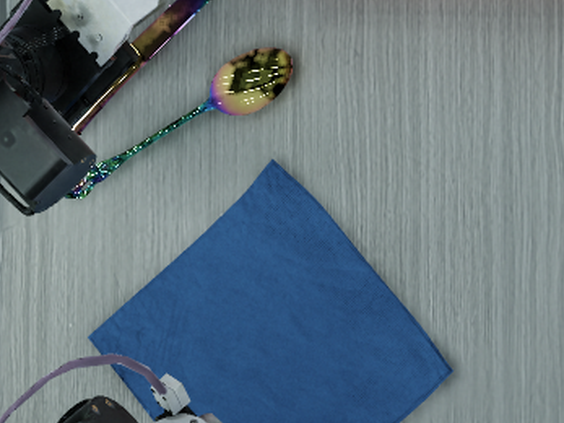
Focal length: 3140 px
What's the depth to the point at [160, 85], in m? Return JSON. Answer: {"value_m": 2.35}
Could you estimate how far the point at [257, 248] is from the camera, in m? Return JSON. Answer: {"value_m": 2.33}
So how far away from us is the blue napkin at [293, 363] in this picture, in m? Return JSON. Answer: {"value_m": 2.32}
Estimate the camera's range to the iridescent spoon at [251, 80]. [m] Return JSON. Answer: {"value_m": 2.33}
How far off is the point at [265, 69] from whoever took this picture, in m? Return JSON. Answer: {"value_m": 2.33}
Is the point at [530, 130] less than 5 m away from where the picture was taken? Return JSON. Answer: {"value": true}
